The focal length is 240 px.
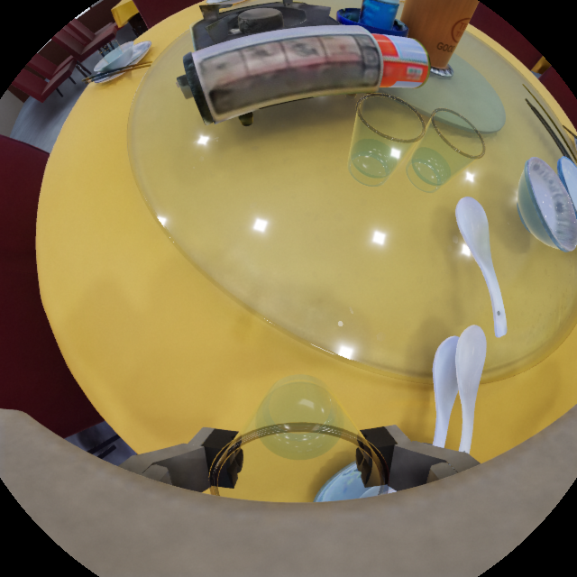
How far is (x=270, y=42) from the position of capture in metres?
0.123

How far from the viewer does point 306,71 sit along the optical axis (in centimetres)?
14.3

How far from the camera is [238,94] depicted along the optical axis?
15.1 centimetres

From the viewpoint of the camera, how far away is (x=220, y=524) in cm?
2.3

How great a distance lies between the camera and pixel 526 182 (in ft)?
0.452

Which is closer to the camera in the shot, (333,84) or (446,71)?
(333,84)

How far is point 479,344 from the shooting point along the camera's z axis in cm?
15.5

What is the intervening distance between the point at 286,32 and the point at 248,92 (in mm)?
76

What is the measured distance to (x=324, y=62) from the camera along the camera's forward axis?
0.137 metres

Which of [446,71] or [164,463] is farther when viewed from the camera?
[446,71]

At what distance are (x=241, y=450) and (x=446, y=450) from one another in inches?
2.86

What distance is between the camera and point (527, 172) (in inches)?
5.29

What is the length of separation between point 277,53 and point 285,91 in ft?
0.126

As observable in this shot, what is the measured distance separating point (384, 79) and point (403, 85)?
0.034 metres

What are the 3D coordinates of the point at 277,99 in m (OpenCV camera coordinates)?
(-0.010, -0.171, 0.168)

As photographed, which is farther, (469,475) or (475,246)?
(475,246)

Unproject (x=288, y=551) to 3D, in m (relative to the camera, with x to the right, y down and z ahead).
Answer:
(0.000, 0.036, 0.018)
